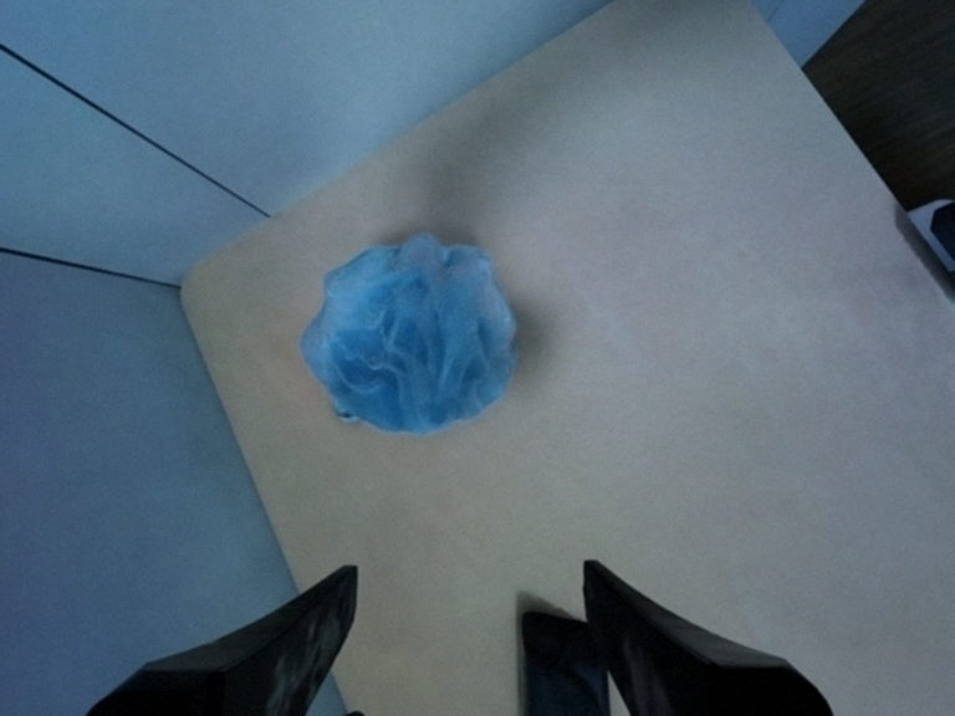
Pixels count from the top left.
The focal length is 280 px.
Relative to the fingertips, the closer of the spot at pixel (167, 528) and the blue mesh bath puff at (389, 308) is the blue mesh bath puff at (389, 308).
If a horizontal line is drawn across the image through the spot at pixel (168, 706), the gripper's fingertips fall above it.
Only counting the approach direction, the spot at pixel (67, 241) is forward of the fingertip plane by 8 cm.
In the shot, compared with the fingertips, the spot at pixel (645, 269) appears higher.
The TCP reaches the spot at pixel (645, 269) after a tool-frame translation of 15 cm to the right, 19 cm up and 9 cm forward.
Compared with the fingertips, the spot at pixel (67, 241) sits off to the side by 33 cm to the left.
